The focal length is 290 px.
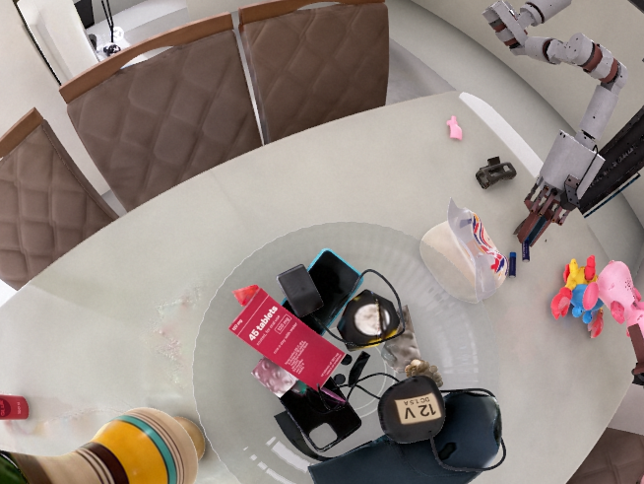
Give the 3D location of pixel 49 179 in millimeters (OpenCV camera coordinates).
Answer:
(-671, -160, 493)

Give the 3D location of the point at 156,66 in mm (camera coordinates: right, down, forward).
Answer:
(-367, -385, 494)

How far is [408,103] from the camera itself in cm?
63.4

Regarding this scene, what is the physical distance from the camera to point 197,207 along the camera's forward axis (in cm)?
49.2

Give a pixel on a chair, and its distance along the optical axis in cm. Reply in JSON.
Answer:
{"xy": [191, 100], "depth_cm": 58.7}

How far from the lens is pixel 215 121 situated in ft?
2.152

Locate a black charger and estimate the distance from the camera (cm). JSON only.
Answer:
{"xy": [419, 395], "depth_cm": 31.7}

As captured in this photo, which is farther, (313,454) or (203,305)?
(203,305)

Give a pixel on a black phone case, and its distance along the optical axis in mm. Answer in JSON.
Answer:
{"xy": [297, 398], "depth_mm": 344}

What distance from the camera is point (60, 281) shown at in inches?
16.48

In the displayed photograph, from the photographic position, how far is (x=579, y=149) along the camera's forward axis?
290mm

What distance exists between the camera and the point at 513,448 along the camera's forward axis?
329 millimetres

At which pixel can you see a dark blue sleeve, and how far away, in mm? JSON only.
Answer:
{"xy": [415, 476], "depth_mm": 263}

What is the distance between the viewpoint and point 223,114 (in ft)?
2.146

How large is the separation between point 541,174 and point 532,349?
0.993 ft

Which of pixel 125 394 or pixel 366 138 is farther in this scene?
pixel 366 138

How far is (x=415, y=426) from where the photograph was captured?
29.5cm

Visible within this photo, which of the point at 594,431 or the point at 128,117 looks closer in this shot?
the point at 594,431

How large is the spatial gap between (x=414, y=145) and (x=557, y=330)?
0.480 metres

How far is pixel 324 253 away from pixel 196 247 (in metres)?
0.228

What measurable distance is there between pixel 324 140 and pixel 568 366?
26.25 inches
